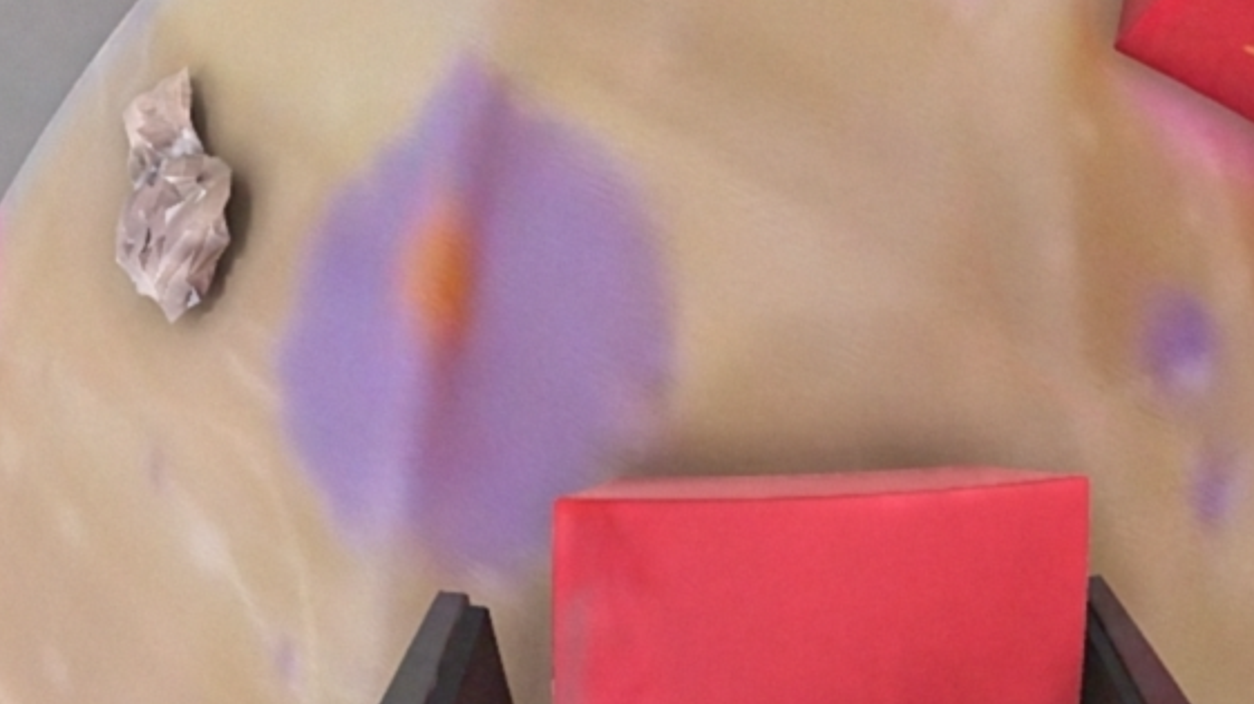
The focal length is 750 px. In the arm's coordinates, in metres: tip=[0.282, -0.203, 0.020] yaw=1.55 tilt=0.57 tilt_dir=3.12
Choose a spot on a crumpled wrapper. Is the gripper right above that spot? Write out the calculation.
Crumpled wrapper: pixel (157, 235)
Going straight down, the gripper lands at: (763, 621)
Error right in the picture: about -0.119 m
Error up in the picture: about 0.067 m
Picture right, in the arm's axes = (cos(yaw), sin(yaw)) = (cos(1.55), sin(1.55)) = (0.021, 1.000)
Picture up, in the arm's axes = (-sin(yaw), cos(yaw)) = (-1.000, 0.021)
Move = error right * picture right + error up * picture up = -0.119 * (0.021, 1.000) + 0.067 * (-1.000, 0.021) = (-0.069, -0.118) m
New position = tip + move = (0.282, -0.203) + (-0.069, -0.118) = (0.213, -0.321) m
Length of the move = sqrt((-0.069)^2 + (-0.118)^2) = 0.137 m
Lined up (within 0.02 m)? 0.137 >= 0.02, so no
